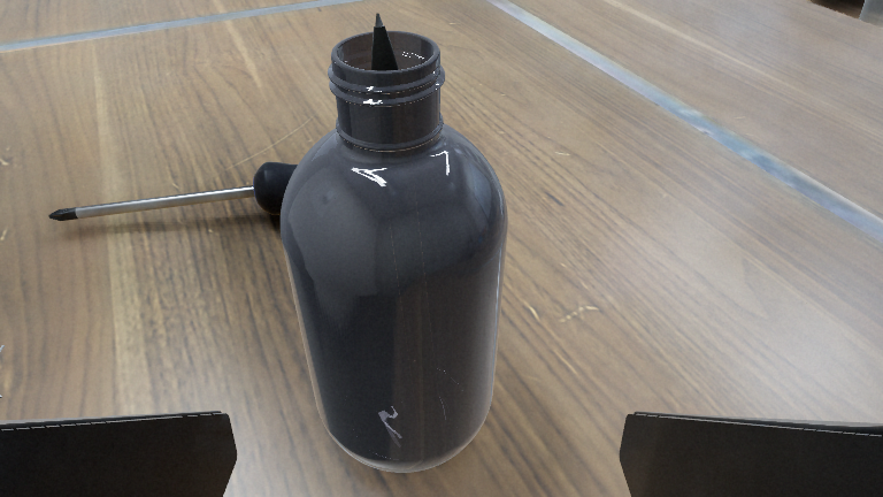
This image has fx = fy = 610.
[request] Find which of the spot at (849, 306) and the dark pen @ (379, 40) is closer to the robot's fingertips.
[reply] the dark pen @ (379, 40)
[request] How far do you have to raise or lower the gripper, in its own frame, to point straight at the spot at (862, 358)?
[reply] down 0.072 m
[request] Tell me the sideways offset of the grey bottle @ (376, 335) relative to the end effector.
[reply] left 0.014 m
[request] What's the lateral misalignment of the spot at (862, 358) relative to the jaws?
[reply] right 0.175 m
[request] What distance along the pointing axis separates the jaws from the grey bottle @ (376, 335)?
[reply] 0.040 m
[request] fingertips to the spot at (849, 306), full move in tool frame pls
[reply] right 0.184 m, down 0.066 m, forward 0.141 m
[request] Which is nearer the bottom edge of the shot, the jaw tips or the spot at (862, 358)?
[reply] the jaw tips
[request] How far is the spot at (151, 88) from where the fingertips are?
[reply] 0.409 m
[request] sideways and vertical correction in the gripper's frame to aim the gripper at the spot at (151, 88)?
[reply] left 0.206 m, down 0.021 m
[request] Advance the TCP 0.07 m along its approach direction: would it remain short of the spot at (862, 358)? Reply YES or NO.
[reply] YES
